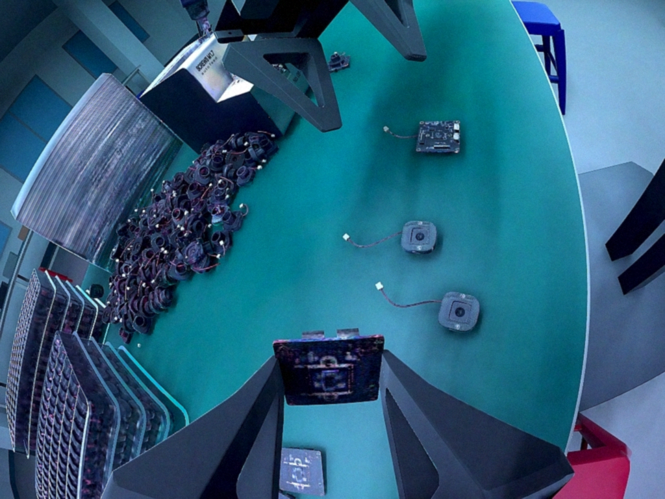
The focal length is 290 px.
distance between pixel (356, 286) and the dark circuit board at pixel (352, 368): 12.5 cm
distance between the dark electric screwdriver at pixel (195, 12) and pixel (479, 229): 38.3 cm
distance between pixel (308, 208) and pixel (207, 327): 15.7 cm
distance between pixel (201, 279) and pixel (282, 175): 14.8 cm
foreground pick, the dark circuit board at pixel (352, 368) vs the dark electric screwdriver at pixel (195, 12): the dark circuit board
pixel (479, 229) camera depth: 20.1 cm
